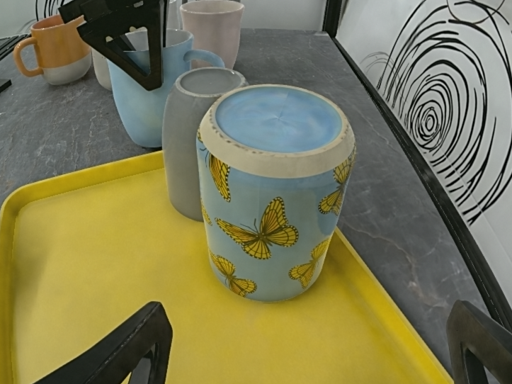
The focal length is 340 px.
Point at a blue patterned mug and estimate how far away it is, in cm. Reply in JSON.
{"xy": [282, 178], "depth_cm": 14.7}
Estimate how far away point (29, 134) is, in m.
0.321
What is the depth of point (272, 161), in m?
0.145
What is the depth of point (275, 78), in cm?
47.9
